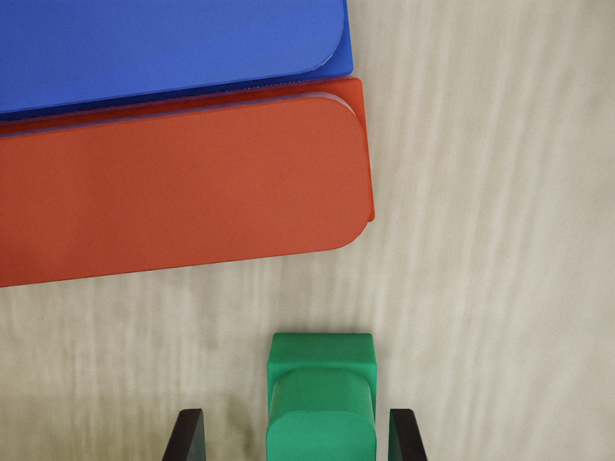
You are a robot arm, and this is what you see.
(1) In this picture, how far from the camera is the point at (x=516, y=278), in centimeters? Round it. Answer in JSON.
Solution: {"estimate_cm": 16}
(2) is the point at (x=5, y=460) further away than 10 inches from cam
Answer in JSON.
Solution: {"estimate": false}
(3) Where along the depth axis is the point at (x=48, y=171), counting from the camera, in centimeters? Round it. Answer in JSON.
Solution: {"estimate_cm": 10}
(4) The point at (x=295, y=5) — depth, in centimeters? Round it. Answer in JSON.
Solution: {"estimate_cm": 9}
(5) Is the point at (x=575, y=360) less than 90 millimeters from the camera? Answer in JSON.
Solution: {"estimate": false}
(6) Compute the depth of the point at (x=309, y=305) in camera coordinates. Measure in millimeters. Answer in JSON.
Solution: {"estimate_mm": 168}
